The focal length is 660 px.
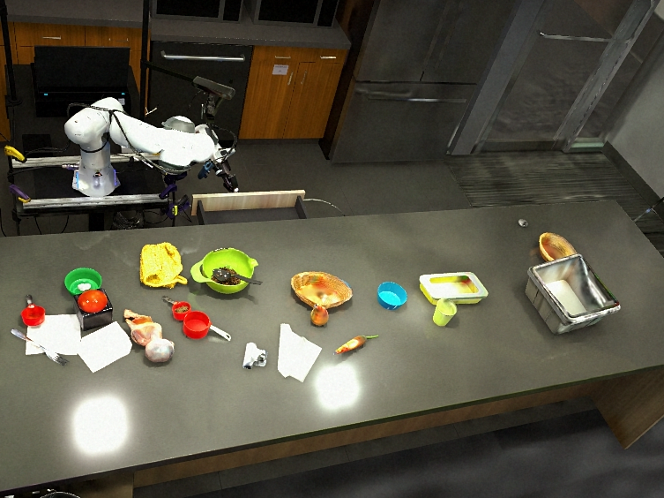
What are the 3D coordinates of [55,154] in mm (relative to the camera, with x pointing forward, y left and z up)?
(2861, 1197, 410)

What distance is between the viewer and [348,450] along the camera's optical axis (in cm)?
313.8

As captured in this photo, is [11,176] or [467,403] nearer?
[467,403]

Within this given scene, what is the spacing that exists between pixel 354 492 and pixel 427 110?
8.470ft

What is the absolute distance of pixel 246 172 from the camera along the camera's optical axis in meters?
4.355

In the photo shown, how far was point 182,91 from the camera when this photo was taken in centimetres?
401.5

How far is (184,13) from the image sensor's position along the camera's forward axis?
381.2 cm

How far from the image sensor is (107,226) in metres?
3.748

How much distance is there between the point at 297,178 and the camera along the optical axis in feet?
14.550

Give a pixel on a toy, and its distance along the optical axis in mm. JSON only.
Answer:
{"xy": [160, 348], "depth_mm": 2133}

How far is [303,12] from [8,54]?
5.966ft

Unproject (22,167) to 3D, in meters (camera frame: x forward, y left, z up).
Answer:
(2.763, 1.292, 0.341)

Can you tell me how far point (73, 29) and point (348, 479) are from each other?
270.7 cm

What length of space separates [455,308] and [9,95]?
222.0cm

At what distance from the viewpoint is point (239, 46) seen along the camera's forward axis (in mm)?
3910

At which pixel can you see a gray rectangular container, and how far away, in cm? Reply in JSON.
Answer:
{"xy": [563, 280], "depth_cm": 293.5}

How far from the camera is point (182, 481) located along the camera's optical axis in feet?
9.354

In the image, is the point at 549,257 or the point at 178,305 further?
the point at 549,257

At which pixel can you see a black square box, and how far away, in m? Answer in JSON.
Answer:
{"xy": [87, 309], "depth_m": 2.142}

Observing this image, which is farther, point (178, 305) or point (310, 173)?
point (310, 173)

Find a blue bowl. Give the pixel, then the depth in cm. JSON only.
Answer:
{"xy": [387, 298], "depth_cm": 261.2}

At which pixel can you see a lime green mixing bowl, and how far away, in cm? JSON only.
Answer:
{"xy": [241, 265], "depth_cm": 250.4}

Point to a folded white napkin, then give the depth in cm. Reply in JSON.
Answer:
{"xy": [295, 364], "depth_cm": 229.3}
